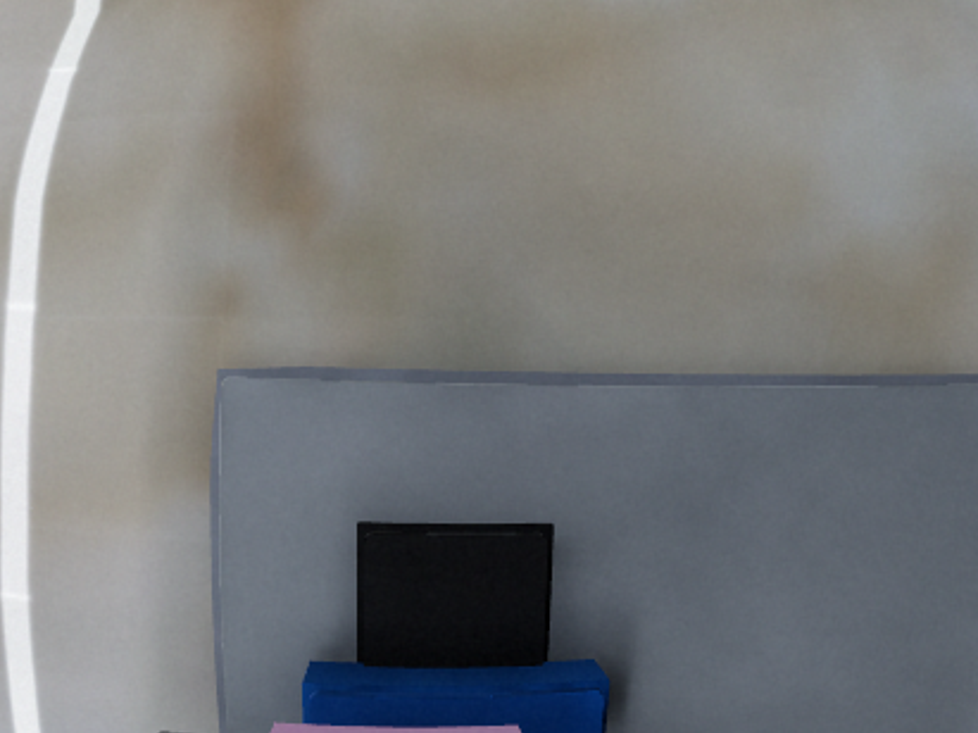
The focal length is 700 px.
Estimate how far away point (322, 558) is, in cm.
10.9
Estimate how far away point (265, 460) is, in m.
0.110
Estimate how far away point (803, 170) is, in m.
0.125
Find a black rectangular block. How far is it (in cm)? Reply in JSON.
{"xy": [443, 612], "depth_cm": 10.6}
